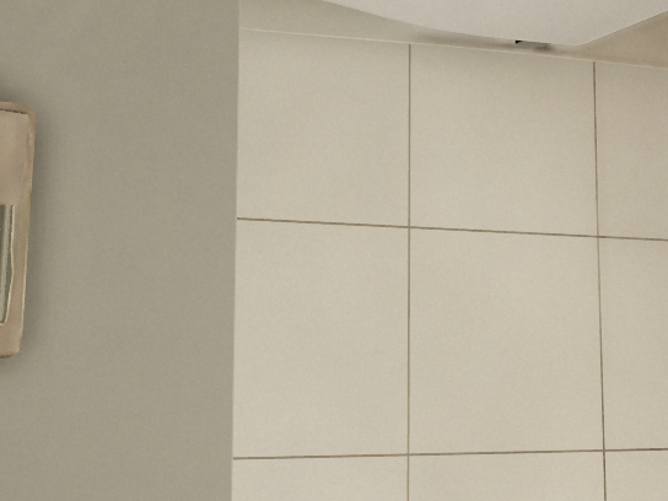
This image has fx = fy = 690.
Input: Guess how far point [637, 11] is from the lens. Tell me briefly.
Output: About 1.36 m.
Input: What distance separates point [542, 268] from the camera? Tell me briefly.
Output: About 1.56 m from the camera.
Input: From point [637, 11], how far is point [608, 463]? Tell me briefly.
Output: ~0.90 m
